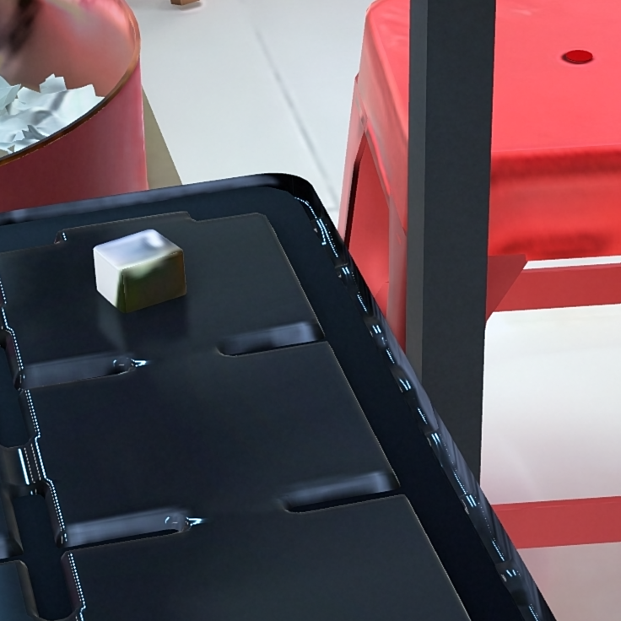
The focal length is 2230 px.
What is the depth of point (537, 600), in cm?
55.2
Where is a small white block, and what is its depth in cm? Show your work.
Location: (137, 269)
Edge pixels: (97, 284), (183, 256)
Apparent span = sqrt((183 - 97)**2 + (284 - 256)**2) = 90 px
True span ~ 2.9 cm
Distance from the camera = focal length * true span / apparent span = 2230 * 2.9 / 90 = 71.9 cm
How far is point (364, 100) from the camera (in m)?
1.784
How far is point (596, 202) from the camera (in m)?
1.577
